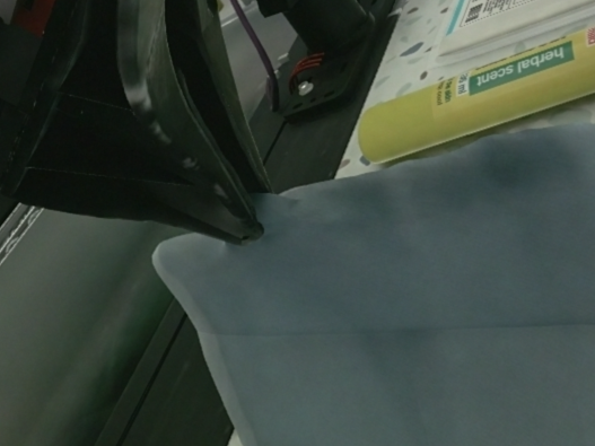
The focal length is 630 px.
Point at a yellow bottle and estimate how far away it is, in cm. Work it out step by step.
Location: (385, 124)
Endpoints: (513, 54), (533, 112)
Apparent size = sqrt((533 - 513)^2 + (112 - 54)^2) = 61 px
True size ≈ 3.6 cm
Distance from the camera = focal length * true size / apparent size = 630 * 3.6 / 61 = 37.2 cm
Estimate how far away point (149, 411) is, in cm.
38.6
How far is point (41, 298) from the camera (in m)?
0.630
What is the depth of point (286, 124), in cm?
56.3
